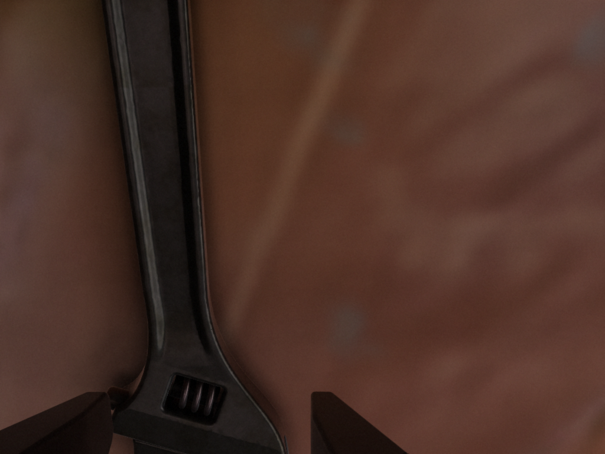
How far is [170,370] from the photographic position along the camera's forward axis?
189 millimetres

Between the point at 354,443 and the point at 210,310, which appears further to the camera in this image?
the point at 210,310

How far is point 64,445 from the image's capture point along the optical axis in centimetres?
11.1

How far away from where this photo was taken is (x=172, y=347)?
0.617 feet

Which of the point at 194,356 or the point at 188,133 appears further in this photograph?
the point at 194,356

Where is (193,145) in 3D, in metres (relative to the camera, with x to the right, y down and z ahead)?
(-0.026, -0.020, 0.169)

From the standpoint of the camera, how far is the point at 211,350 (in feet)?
0.618

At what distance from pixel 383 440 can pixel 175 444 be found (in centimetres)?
10.7

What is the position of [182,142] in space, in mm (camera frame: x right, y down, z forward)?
(-29, -20, 170)

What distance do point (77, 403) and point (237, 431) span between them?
0.261 feet

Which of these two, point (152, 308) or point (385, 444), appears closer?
point (385, 444)

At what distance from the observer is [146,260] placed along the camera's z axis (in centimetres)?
17.9

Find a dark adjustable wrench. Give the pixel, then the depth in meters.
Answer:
(208, 415), 0.197 meters

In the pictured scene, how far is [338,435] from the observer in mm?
106

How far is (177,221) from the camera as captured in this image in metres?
0.177

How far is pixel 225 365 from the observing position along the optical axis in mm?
190

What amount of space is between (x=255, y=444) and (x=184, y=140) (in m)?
0.087
